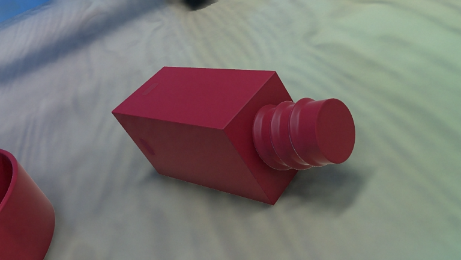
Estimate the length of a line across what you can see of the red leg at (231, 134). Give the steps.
Actual span ~ 4.8 cm
Endpoints: (216, 190), (249, 69)
Apparent span = sqrt((249 - 216)**2 + (190 - 69)**2) = 125 px
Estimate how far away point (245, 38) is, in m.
0.288
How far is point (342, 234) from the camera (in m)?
0.142
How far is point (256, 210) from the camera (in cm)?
16.3
